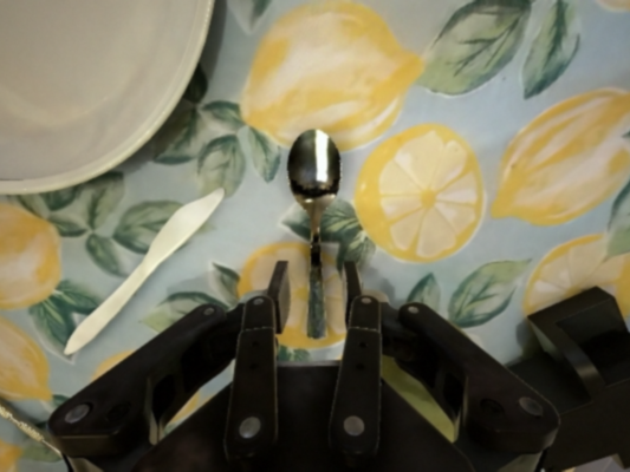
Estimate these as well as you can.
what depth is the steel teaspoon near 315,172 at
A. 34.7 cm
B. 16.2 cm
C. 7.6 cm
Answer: B.
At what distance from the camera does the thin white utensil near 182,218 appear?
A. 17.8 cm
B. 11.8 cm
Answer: A.
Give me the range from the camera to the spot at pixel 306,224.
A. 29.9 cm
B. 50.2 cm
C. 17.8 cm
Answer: C.
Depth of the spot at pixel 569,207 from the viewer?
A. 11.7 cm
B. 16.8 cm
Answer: B.
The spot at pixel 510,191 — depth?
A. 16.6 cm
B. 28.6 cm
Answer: A.
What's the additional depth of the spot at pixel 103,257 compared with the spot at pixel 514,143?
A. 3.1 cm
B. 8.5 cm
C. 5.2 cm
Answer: A.
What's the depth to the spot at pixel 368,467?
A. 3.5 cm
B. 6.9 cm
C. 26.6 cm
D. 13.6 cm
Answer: B.
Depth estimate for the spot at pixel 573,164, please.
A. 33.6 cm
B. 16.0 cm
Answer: B.
